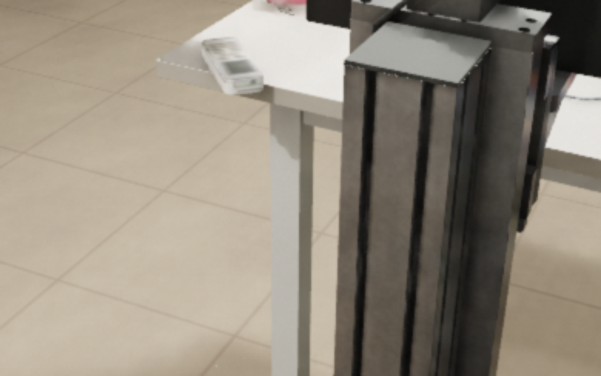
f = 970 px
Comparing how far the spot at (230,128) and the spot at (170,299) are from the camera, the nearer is the spot at (170,299).
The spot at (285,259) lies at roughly 142 cm from the camera.
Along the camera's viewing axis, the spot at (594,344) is 230 cm out.
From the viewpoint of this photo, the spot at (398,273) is 71 cm away.
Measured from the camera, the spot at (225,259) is 260 cm away.
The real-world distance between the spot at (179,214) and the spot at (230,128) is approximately 54 cm.
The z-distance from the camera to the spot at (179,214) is 279 cm.
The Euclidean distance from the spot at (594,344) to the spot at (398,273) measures 175 cm.
